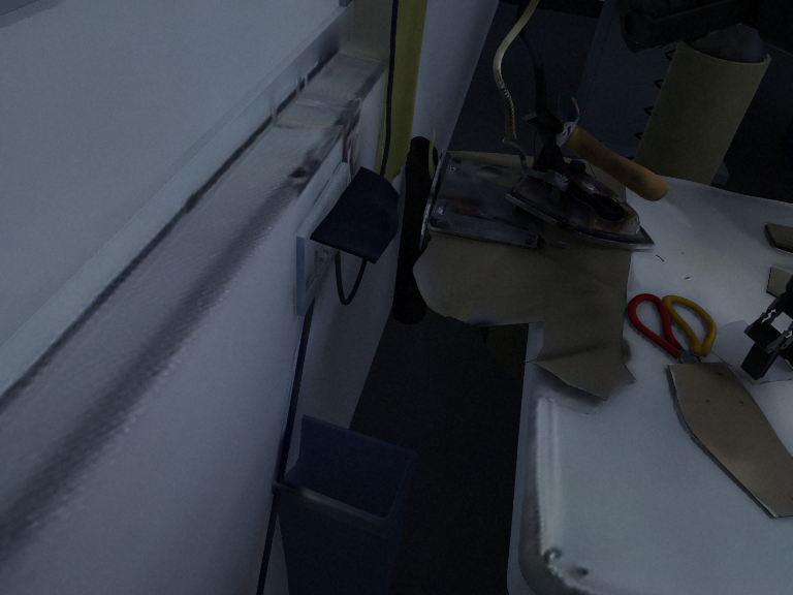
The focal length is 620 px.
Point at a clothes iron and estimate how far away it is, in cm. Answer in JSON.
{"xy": [552, 200], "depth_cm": 87.2}
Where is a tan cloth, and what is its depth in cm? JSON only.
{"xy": [573, 268], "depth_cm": 85.0}
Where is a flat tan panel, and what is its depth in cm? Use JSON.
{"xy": [750, 434], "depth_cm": 65.2}
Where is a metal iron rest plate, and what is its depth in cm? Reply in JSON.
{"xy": [472, 200], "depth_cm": 95.1}
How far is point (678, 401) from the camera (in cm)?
67.5
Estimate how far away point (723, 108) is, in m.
1.101
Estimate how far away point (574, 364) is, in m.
0.687
